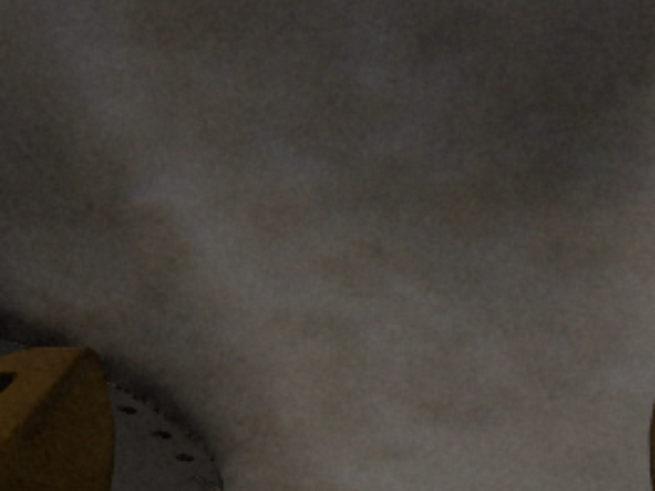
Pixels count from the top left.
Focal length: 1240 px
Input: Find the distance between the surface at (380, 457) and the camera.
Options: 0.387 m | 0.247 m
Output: 0.247 m
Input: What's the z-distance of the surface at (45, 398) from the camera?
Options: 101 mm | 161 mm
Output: 101 mm
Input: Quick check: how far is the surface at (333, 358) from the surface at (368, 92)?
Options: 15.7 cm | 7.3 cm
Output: 7.3 cm
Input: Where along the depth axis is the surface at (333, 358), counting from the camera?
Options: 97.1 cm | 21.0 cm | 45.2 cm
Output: 21.0 cm
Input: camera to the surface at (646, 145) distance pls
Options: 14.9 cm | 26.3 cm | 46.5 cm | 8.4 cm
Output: 14.9 cm
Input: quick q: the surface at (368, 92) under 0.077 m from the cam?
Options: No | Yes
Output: No
